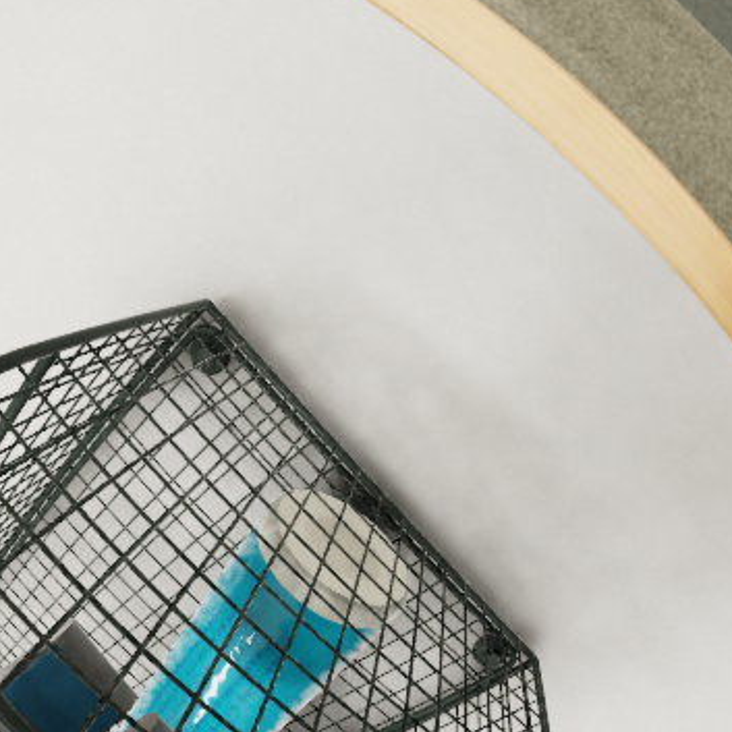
how far away is the point at (x=426, y=202) from the point at (x=181, y=262)
Measure in mm. Digits only. 95
How far from the camera would you say the point at (x=645, y=390) is, in mm? Digits only. 192
What's the distance from my viewpoint to the point at (x=513, y=616), in mm? Digits only. 219
Depth of the point at (x=426, y=202) from the viewer, in mm? Digits only. 191
What is the distance between the camera and the point at (x=328, y=237), in mm? Digits only. 199
What's the camera's distance to the point at (x=728, y=538), in mm? Digits only. 197
So is the point at (x=291, y=316) further from the camera than 400 mm, would you say? No
What's the depth of the point at (x=181, y=262) in this frame, in mm? Digits only. 208
